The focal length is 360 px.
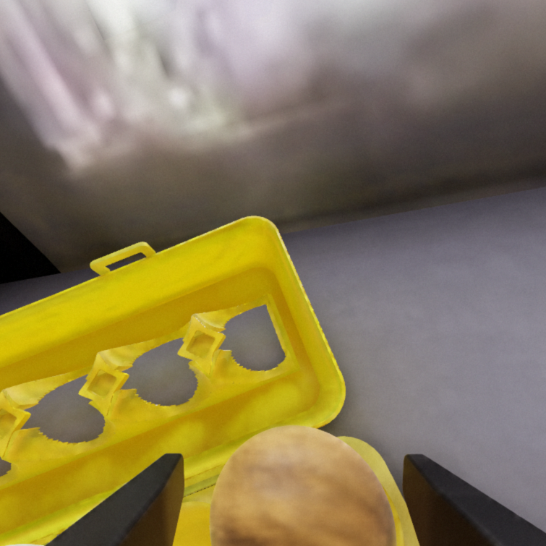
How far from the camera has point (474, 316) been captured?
16.9cm

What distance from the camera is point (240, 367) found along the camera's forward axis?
154mm

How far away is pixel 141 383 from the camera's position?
20.2 centimetres

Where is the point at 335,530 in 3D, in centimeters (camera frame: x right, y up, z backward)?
(1.2, -5.1, -7.0)

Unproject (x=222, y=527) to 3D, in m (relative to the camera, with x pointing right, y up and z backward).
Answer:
(-0.010, -0.053, -0.074)

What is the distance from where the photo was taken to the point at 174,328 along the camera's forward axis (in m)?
0.179

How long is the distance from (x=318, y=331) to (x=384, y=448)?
51 mm

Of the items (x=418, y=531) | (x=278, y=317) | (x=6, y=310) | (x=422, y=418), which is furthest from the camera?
(x=6, y=310)

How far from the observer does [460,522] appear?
6.1cm

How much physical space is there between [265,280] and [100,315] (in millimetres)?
84

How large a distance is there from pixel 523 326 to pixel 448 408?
0.054 metres

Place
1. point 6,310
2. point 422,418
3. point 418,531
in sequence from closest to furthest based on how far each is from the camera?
point 418,531, point 422,418, point 6,310

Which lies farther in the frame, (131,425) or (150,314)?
(150,314)

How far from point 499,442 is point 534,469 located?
0.038 ft

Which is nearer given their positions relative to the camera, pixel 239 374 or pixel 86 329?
pixel 239 374

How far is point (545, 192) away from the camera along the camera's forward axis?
8.88 inches

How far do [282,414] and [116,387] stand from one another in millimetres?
69

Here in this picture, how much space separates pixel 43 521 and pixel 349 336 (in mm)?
154

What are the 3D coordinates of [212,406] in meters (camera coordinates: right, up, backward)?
(-0.027, -0.060, -0.161)

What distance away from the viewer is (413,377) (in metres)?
0.155

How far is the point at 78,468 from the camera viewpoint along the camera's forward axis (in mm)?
159

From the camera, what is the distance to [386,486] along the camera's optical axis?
0.334 feet

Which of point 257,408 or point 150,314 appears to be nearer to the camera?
point 257,408
